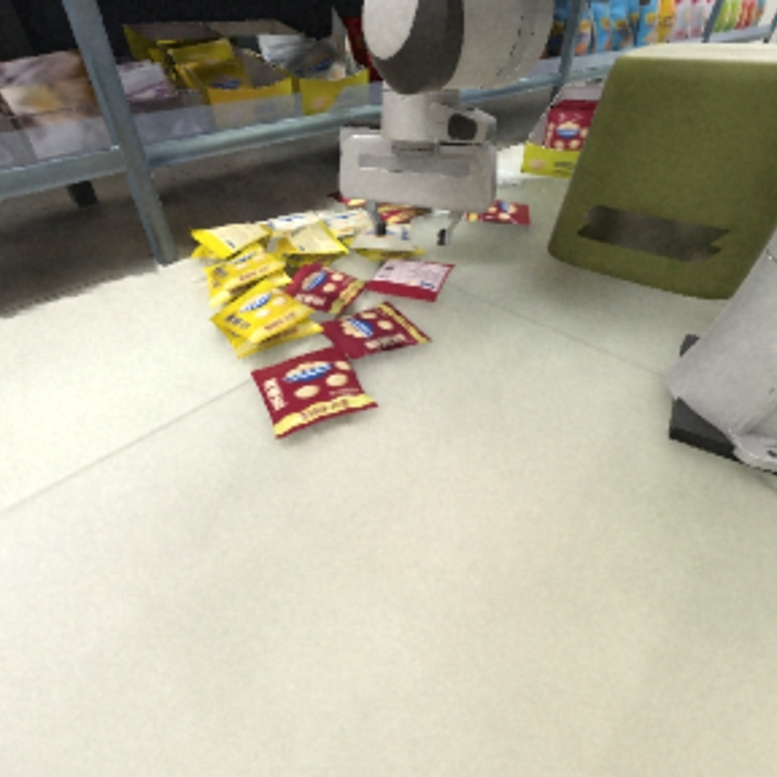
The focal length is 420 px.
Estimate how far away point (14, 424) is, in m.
0.422
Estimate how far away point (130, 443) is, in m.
0.401
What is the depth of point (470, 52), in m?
0.344
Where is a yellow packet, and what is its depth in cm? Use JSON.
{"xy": [227, 244], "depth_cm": 67.8}
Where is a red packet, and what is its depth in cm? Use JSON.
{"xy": [427, 279], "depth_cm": 59.7}
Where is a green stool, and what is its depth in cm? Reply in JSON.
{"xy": [724, 130], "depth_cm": 47.8}
